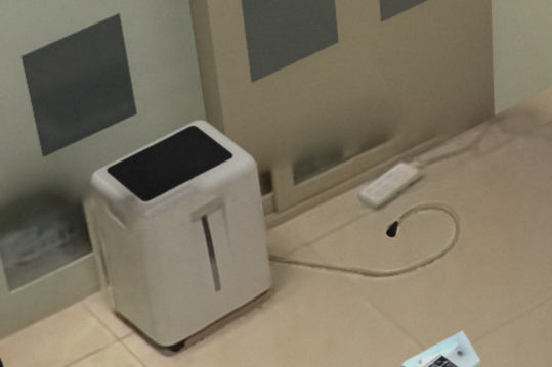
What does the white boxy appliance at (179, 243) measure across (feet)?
About 1.4 ft.
